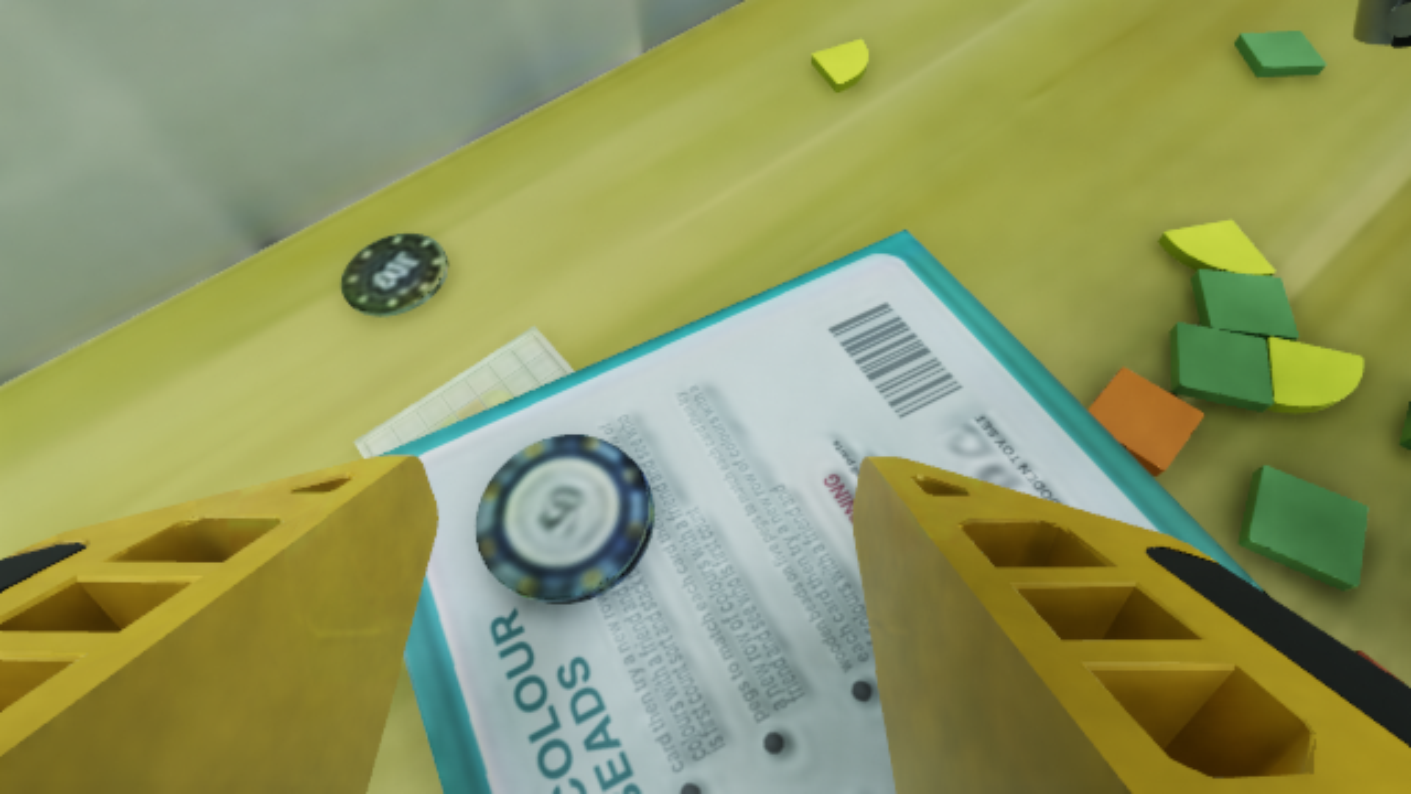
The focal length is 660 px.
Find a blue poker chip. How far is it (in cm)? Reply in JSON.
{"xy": [543, 510], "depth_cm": 15.1}
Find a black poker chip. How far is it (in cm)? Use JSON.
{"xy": [406, 267], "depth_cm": 24.9}
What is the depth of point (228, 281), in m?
0.257
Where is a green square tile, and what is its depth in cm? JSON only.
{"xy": [1279, 501], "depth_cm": 18.0}
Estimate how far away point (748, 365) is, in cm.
17.6
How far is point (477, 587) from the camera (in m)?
0.149
